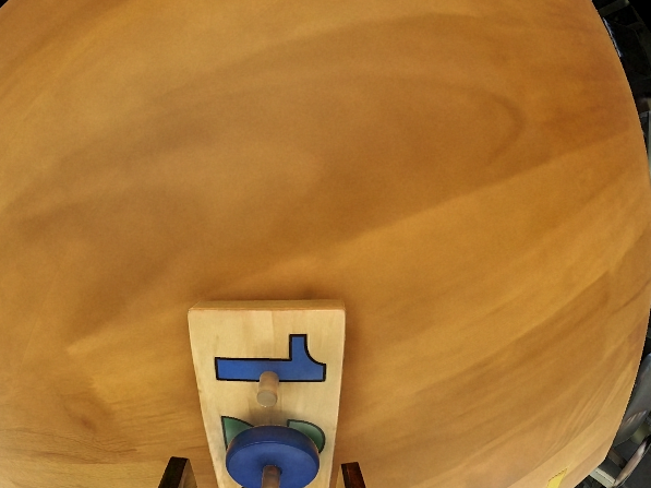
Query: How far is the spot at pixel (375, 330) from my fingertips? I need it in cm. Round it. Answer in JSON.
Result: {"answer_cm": 7}
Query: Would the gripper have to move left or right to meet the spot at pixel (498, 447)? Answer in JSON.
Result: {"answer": "right"}
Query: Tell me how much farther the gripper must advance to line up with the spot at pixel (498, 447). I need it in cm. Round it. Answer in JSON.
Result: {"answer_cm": 2}
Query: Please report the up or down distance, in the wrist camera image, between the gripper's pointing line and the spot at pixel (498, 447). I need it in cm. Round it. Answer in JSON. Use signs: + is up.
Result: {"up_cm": -4}
